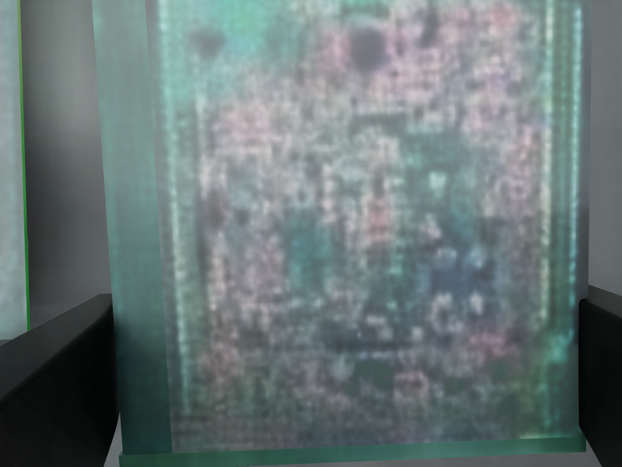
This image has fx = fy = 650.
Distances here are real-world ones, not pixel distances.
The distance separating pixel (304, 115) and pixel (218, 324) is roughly 0.03 m.
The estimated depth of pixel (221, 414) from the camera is 0.10 m.
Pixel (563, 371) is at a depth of 0.10 m.
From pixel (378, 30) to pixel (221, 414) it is 0.06 m.
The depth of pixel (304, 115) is 0.09 m.
